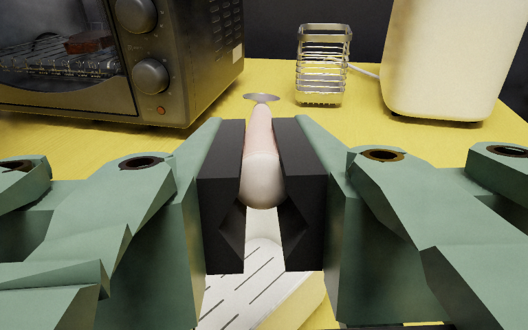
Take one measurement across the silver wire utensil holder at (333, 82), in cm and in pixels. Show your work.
Physical size ≈ 7.3 cm
Edges: (296, 62), (347, 64)
Apparent size = √((347 - 296)² + (64 - 62)²) = 51 px
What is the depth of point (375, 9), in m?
0.76
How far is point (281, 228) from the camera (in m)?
0.07
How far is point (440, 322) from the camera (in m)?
0.18
